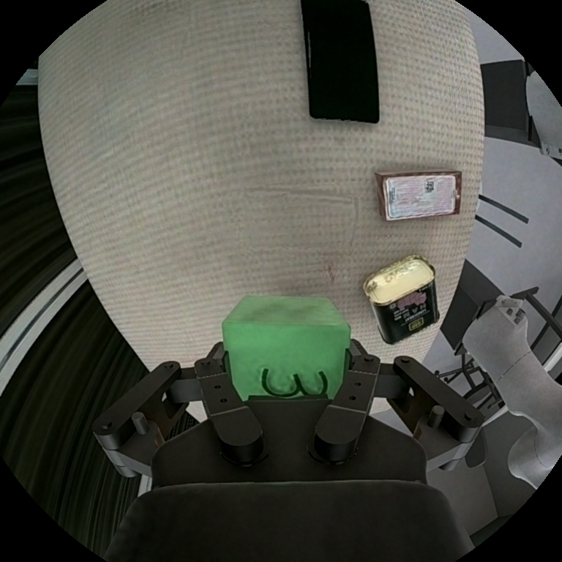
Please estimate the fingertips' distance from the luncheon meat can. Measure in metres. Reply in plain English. Distance from the fingertips to the luncheon meat can: 0.181 m.
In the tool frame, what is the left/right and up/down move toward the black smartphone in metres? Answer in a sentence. To line the gripper up with the black smartphone, it should move 0.062 m right and 0.282 m up.
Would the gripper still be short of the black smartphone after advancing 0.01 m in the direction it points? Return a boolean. True
